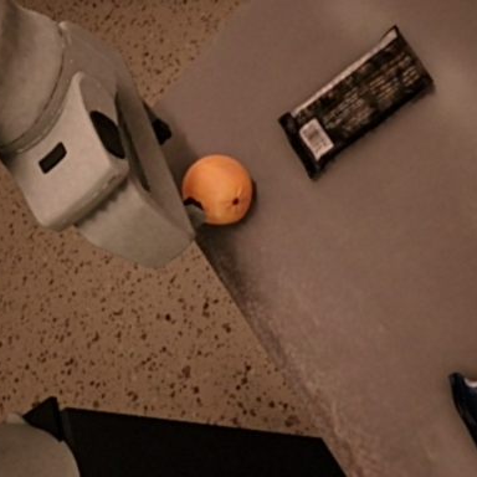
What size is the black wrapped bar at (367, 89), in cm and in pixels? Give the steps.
Actual span ≈ 11.6 cm
Edges: (293, 150), (414, 52)
Span in pixels = √((414 − 293)² + (150 − 52)²) = 156 px
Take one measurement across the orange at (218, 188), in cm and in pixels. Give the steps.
Actual span ≈ 5.8 cm
Edges: (195, 163), (243, 214)
Span in pixels = √((243 − 195)² + (214 − 163)²) = 70 px
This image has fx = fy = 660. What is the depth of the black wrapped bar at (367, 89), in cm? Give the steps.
Distance from the camera = focal length × actual span ÷ span in pixels = 660 × 11.6 ÷ 156 = 49.1 cm
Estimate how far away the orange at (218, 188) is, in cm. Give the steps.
Distance from the camera = focal length × actual span ÷ span in pixels = 660 × 5.8 ÷ 70 = 54.7 cm
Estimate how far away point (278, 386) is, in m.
1.46
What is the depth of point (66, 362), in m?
1.93
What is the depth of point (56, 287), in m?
2.04
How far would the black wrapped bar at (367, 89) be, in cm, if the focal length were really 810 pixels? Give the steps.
Distance from the camera = focal length × actual span ÷ span in pixels = 810 × 11.6 ÷ 156 = 60.2 cm
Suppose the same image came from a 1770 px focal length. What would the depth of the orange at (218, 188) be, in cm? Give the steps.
Distance from the camera = focal length × actual span ÷ span in pixels = 1770 × 5.8 ÷ 70 = 146.7 cm
